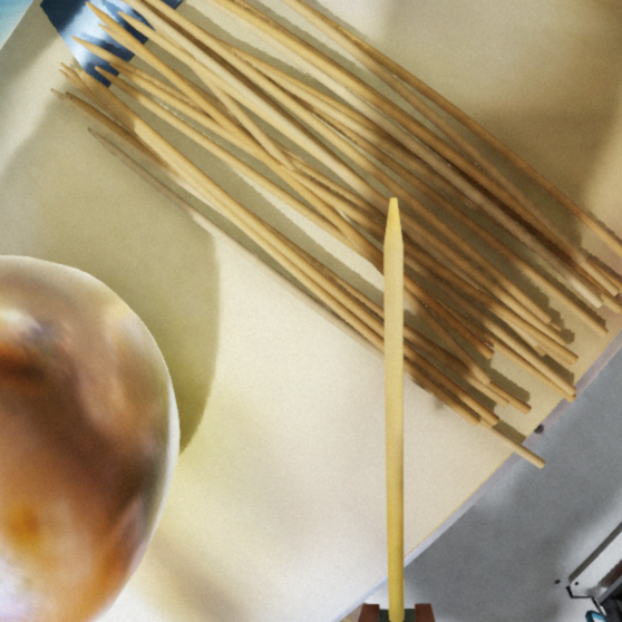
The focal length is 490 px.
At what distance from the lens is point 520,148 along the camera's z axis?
0.161 meters

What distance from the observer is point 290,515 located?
21.0cm

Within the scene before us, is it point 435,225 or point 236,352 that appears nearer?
point 435,225

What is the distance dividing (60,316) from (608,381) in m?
0.561

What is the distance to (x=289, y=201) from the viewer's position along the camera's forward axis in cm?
17.5

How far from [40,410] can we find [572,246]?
0.566ft

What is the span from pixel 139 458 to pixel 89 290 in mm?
62

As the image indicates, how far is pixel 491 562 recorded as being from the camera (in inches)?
22.50

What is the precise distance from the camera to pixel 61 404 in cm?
12.0

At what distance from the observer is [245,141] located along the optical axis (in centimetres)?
17.0

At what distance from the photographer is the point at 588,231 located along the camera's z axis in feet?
0.527

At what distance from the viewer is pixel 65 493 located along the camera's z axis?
112 mm

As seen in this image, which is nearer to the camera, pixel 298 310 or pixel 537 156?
pixel 537 156

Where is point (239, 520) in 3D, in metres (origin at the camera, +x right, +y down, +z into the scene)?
(-0.037, 0.097, 0.216)

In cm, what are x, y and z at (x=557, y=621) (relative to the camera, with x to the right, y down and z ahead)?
(34.7, 48.0, 57.0)

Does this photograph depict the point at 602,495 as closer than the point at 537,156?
No

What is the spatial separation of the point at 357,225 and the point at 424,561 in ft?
1.861
